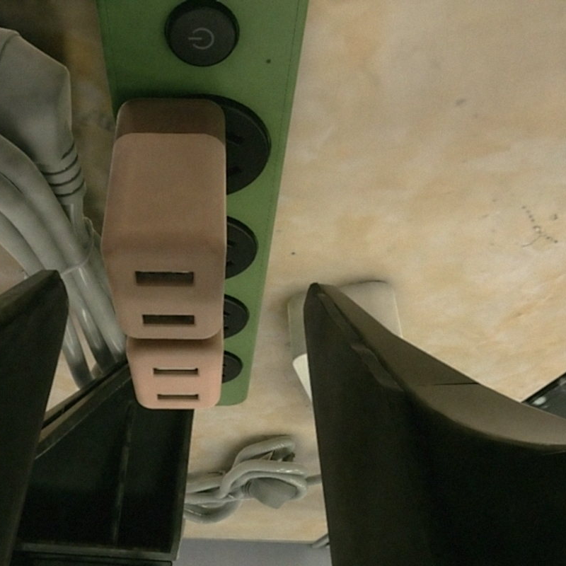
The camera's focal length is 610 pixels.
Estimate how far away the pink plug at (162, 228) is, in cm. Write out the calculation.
Real size ≈ 5.8 cm
Edge pixels: (161, 338), (165, 98)
Size in the image = √((165 - 161)² + (338 - 98)²) = 240 px
Distance from the camera = focal length × real size / size in the image = 610 × 5.8 / 240 = 14.7 cm
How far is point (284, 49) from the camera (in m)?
0.140
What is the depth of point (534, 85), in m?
0.185
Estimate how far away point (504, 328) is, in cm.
31.2
